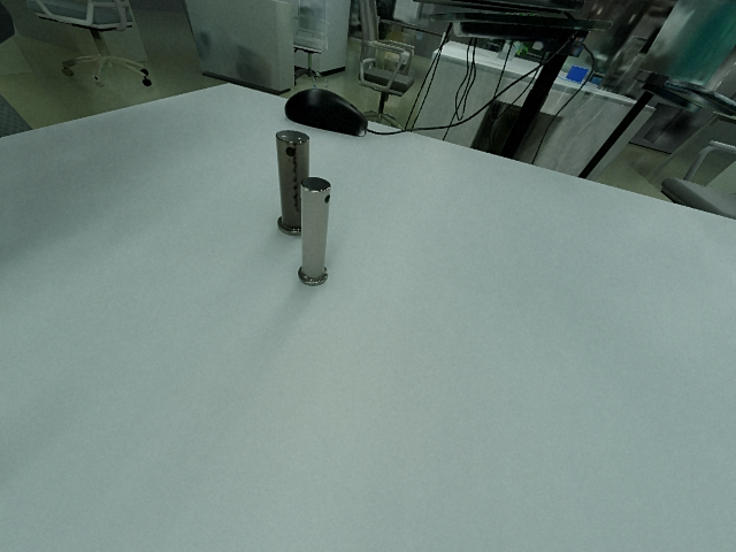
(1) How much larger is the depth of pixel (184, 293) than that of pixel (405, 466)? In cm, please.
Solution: Close to 3.8 cm.
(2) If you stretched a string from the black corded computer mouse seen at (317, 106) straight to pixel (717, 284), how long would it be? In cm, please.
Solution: Best guess: 47.4 cm.
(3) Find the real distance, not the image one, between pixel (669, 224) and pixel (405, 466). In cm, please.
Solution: Roughly 46.6 cm in a straight line.
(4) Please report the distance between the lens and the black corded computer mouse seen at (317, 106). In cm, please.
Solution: It's 34.0 cm away.
